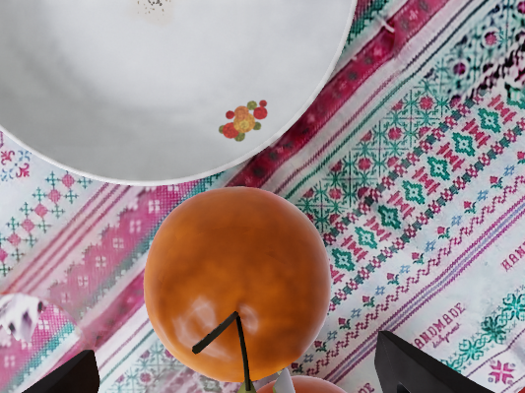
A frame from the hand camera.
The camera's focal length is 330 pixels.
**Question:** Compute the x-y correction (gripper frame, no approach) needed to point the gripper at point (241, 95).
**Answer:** Go 0.3 cm right and 7.5 cm up.

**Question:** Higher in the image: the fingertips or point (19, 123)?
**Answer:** Point (19, 123) is higher in the image.

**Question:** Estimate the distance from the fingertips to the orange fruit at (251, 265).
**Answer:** 2.9 cm in a straight line.

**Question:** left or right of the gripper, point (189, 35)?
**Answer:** From what I can see, left.

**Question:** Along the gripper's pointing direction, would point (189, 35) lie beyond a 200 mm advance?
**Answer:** No.

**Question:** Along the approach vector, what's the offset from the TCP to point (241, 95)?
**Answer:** Around 8.6 cm to go.

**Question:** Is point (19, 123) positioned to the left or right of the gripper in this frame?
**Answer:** My answer: left.

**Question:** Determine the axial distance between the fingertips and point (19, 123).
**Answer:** Point (19, 123): 6.5 cm.

